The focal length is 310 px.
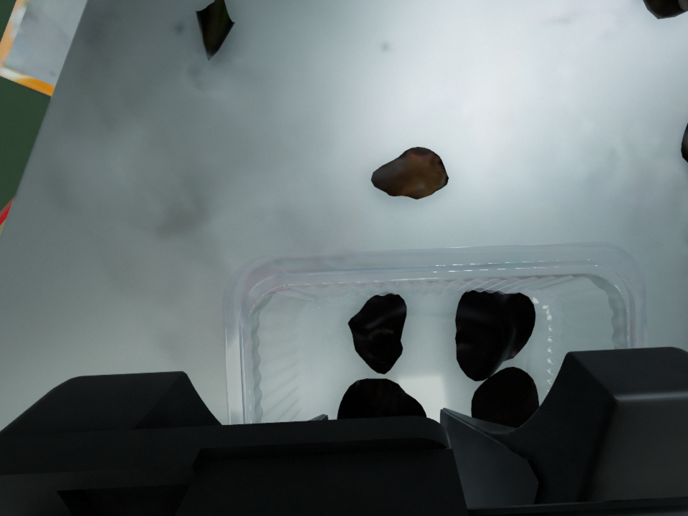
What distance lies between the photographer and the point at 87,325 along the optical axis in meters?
0.18

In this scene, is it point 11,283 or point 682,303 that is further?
point 11,283

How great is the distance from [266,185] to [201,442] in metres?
0.15

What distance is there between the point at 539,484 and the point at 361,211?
13.2 centimetres

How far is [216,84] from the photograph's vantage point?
0.17 meters

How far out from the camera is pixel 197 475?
0.04 meters

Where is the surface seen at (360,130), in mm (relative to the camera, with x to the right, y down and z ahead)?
(11, -67, 166)

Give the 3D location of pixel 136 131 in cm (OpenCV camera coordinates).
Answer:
(-10.6, -6.6, 18.0)

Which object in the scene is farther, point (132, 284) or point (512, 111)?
point (132, 284)

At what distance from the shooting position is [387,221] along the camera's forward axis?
0.540 feet

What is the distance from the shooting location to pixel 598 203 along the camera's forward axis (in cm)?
15.1

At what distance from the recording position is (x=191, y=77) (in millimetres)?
176

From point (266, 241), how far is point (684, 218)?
223 mm

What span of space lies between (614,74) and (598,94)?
14mm

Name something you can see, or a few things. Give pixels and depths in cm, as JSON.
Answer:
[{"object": "loose mushroom", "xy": [482, 342], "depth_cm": 14.6}]

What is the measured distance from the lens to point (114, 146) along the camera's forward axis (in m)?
0.18

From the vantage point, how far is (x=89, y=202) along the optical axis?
183 mm
